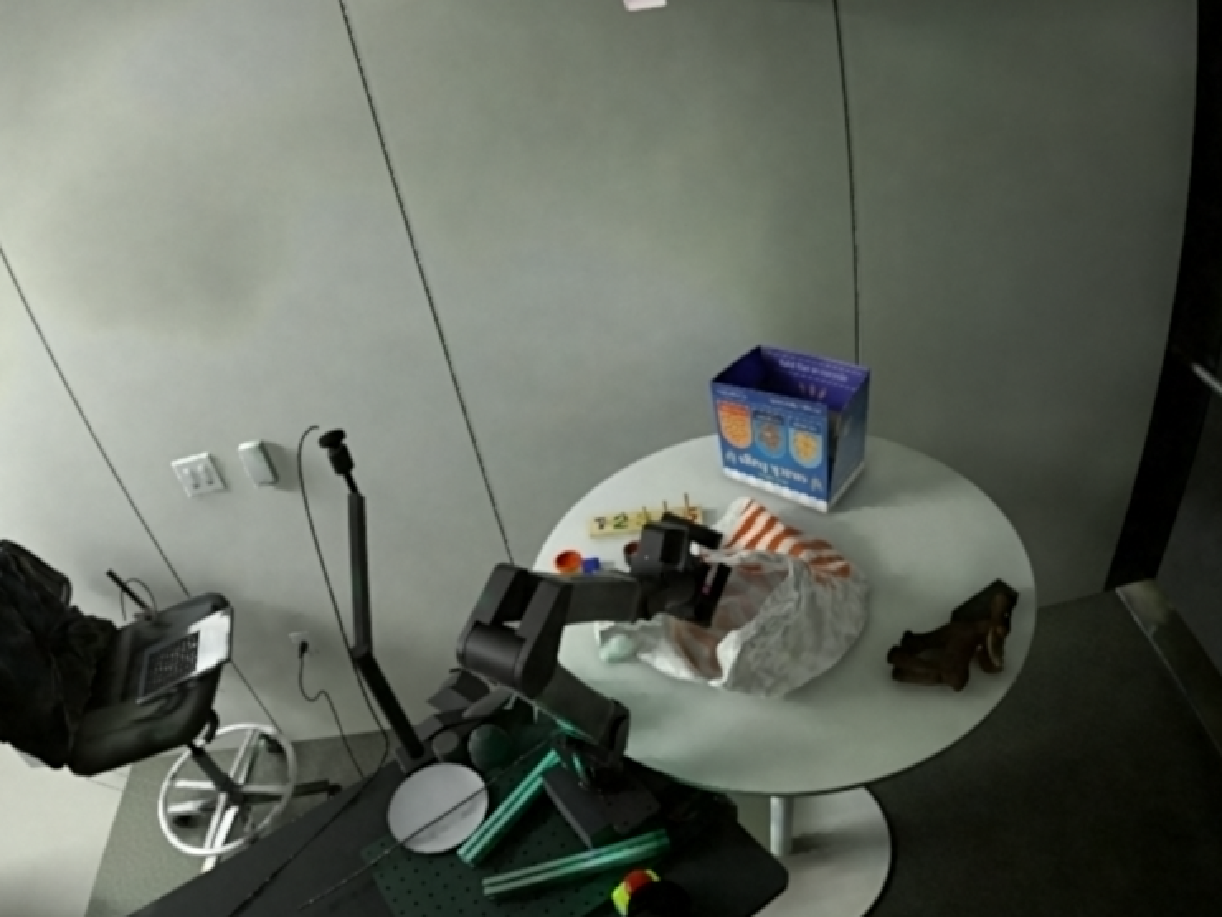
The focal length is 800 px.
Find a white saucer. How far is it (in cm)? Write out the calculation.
Pixel: (408, 808)
Endpoints: (388, 820), (467, 768)
Size in pixels = √((467 - 388)² + (820 - 768)²) = 95 px
Actual size ≈ 15.3 cm
Depth = focal length · actual size / size in pixels = 800 · 15.3 / 95 = 128.8 cm
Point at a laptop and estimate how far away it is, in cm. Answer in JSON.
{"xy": [203, 653], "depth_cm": 192.7}
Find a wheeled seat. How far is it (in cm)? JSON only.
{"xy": [35, 645], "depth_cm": 180.0}
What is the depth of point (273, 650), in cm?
241.0
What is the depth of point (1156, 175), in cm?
147.6
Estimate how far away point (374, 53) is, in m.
1.346
